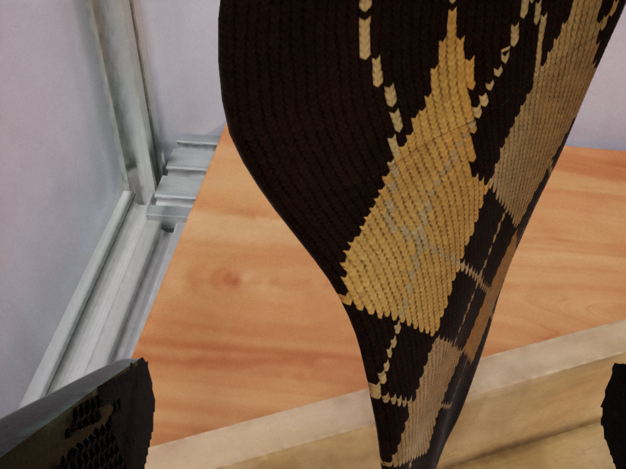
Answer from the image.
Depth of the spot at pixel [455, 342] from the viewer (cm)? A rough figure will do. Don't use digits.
Seventeen centimetres
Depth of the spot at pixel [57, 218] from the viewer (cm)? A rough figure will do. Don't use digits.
Thirty-nine centimetres
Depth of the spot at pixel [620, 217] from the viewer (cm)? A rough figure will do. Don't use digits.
Forty-two centimetres
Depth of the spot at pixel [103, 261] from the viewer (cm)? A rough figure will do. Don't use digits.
Forty-five centimetres
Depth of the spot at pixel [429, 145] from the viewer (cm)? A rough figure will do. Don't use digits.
Twelve centimetres
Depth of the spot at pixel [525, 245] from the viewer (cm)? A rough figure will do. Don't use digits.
Forty centimetres
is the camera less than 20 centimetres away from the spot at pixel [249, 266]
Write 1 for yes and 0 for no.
0
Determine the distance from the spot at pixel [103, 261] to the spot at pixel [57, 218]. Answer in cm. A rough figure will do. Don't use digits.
Six centimetres
